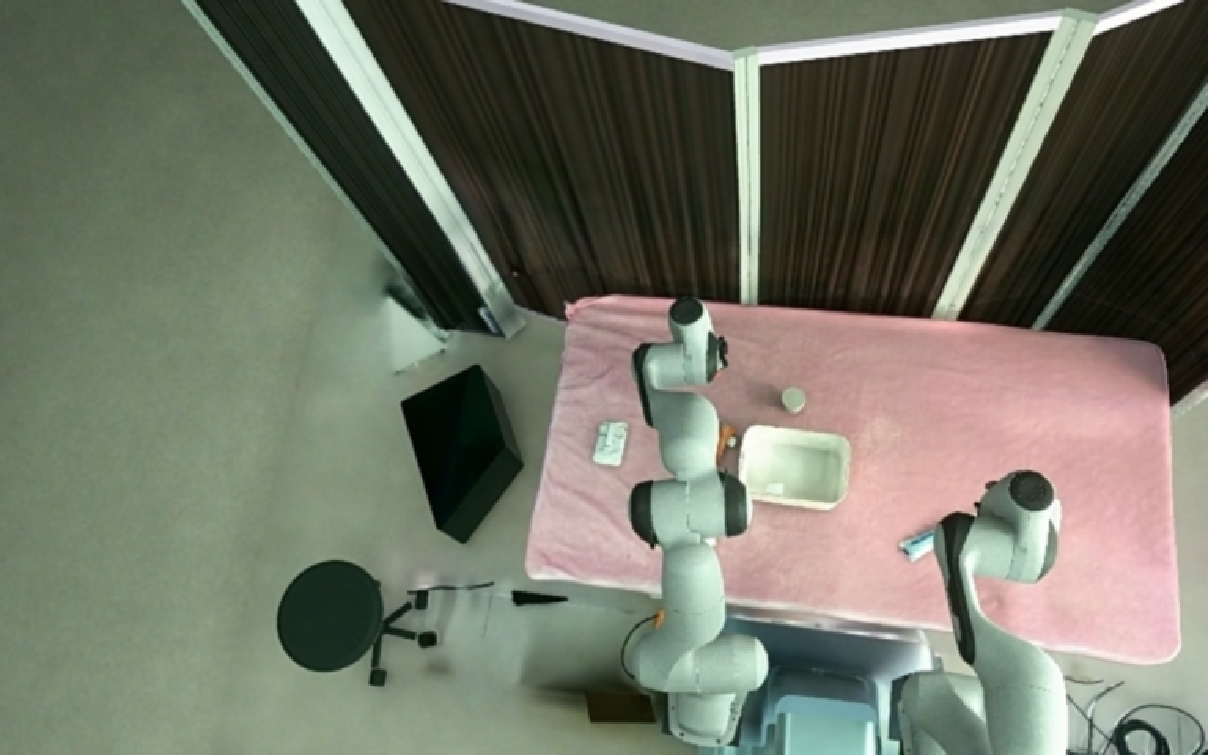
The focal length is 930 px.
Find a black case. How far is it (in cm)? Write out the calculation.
Position in the image: (474, 460)
Edges: (441, 380), (486, 515)
Apparent span = sqrt((486 - 441)^2 + (515 - 380)^2) = 142 px
Actual span: about 46.1 cm
Depth = focal length * actual span / apparent span = 930 * 46.1 / 142 = 301.9 cm
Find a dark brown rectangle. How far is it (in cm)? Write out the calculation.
Position in the image: (618, 703)
Edges: (587, 707), (653, 707)
Apparent span = 653 - 587 = 66 px
Actual span: about 19.7 cm
Depth = focal length * actual span / apparent span = 930 * 19.7 / 66 = 277.6 cm
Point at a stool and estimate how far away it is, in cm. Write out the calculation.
Position in the image: (320, 637)
Edges: (312, 670), (374, 580)
Apparent span = sqrt((374 - 312)^2 + (670 - 580)^2) = 109 px
Actual span: about 28.0 cm
Depth = focal length * actual span / apparent span = 930 * 28.0 / 109 = 238.9 cm
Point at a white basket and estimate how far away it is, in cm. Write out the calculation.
Position in the image: (774, 458)
Edges: (739, 460), (847, 474)
Apparent span = sqrt((847 - 739)^2 + (474 - 460)^2) = 109 px
Actual span: about 24.6 cm
Depth = focal length * actual span / apparent span = 930 * 24.6 / 109 = 209.9 cm
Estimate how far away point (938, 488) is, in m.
2.139
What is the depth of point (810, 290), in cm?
237.9
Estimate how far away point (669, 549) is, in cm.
161.4
